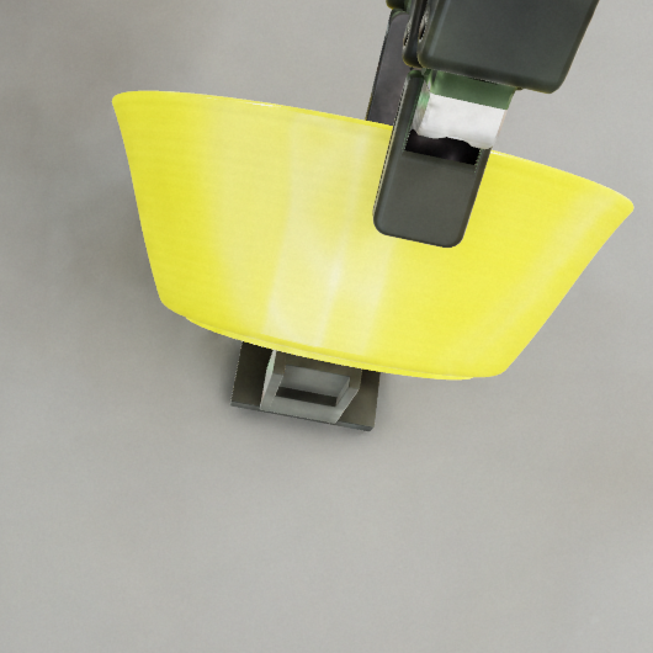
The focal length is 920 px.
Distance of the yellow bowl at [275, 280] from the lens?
Somewhere near 25.8 centimeters.

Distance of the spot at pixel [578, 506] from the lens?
Somewhere near 38.0 centimeters.

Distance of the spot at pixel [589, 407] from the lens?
Somewhere near 39.5 centimeters.

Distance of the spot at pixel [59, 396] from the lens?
Somewhere near 36.1 centimeters.

